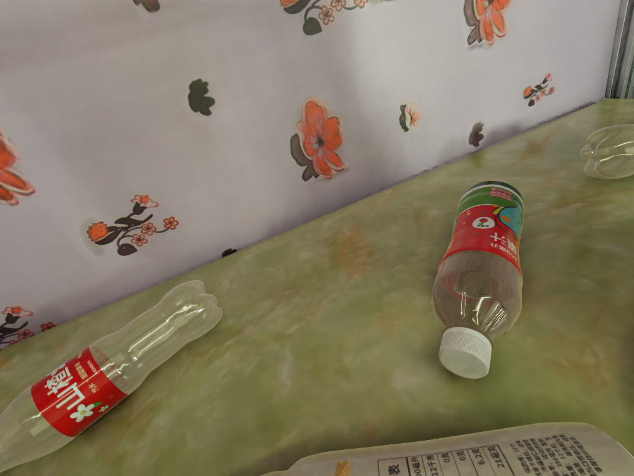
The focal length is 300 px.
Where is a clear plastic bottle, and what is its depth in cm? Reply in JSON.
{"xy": [59, 418], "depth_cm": 24.3}
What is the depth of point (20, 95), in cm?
34.3
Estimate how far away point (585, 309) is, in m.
0.233
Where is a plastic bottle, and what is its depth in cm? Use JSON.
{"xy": [493, 273], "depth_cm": 21.3}
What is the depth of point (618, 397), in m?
0.181
